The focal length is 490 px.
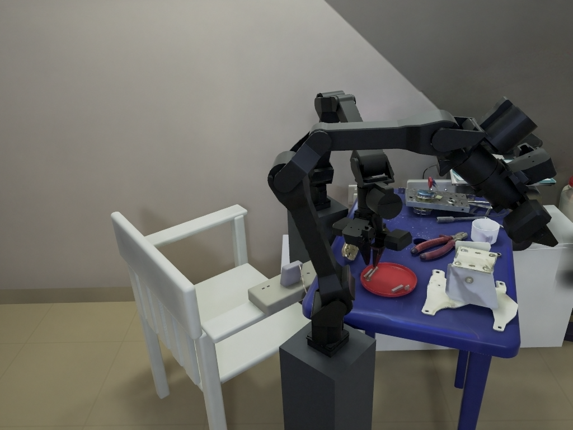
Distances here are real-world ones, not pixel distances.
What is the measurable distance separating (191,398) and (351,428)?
36.14 inches

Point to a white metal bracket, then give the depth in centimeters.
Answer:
(477, 262), 101.7 centimeters

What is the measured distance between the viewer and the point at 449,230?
135.9cm

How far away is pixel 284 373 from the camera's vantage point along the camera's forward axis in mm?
1005

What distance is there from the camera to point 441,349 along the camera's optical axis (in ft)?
6.352

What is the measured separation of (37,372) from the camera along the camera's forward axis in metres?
1.924

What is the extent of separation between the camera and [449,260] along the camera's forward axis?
1226 mm

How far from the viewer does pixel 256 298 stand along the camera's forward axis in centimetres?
120.7

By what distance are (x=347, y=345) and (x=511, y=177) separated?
1.483 feet

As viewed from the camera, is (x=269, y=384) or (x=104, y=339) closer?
(x=269, y=384)

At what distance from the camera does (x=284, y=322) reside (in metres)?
1.483

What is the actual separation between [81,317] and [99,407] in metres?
0.570

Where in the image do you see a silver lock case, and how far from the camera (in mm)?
(423, 201), 1415 mm

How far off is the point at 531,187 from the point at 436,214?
1.245 ft

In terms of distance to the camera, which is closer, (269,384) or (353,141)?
(353,141)

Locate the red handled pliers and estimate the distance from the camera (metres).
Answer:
(452, 241), 1.279 metres

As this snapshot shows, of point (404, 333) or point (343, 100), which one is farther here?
point (343, 100)

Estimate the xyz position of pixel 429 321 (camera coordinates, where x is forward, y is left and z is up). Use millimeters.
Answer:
(1029, -302, -224)

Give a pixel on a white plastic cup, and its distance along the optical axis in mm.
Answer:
(491,229), 1316 mm

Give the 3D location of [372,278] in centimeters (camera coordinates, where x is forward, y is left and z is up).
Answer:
(116.8, -20.6, -15.2)

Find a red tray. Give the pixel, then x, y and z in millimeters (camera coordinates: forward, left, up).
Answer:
(392,274), at (1180, -257, -143)

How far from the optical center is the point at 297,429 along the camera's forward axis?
1054 millimetres
